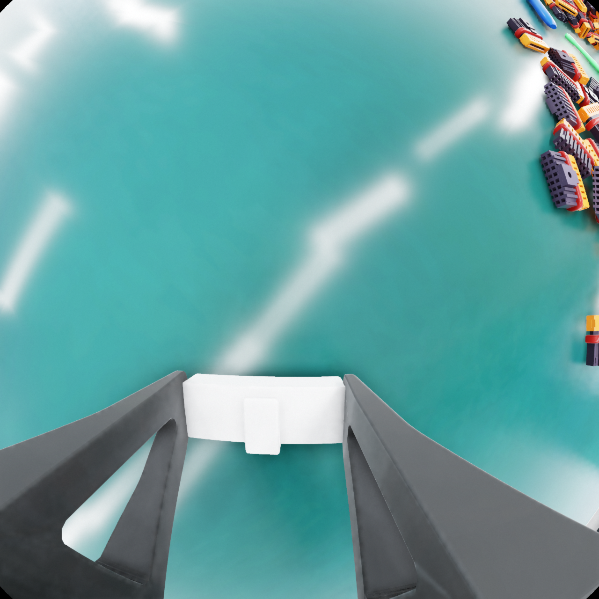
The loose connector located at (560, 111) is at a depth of 10.3 centimetres.
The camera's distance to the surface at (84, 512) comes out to 9.2 centimetres.
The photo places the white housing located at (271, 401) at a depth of 7.4 centimetres.
